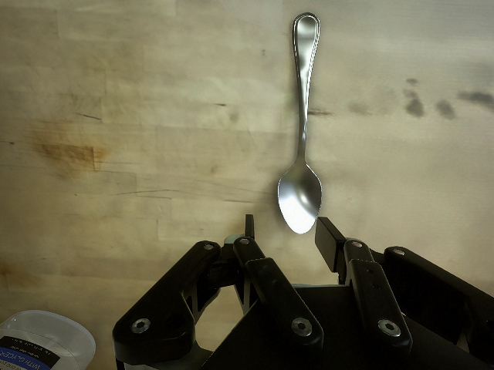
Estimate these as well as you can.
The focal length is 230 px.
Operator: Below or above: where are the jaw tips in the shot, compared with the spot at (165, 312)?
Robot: Above
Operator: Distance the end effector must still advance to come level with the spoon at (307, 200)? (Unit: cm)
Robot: 5.2 cm
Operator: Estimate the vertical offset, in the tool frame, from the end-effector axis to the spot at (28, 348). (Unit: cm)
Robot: Down: 12.8 cm
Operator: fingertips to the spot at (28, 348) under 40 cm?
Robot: Yes
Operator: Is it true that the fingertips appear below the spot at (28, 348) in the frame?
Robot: No
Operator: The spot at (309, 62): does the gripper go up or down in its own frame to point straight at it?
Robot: Up
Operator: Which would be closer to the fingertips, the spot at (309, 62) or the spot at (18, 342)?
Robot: The spot at (309, 62)
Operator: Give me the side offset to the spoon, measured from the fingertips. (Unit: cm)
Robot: Right: 3.0 cm
